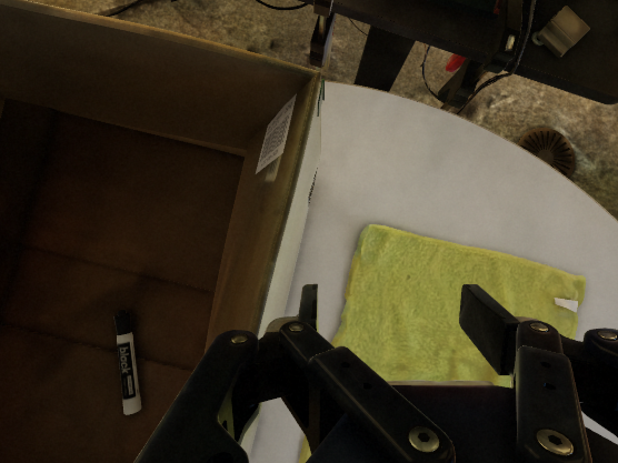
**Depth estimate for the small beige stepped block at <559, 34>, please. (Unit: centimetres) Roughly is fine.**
41

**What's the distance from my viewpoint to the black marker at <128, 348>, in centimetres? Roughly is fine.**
42

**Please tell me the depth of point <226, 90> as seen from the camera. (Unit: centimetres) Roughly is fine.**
25

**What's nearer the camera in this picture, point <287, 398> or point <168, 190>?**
point <287, 398>

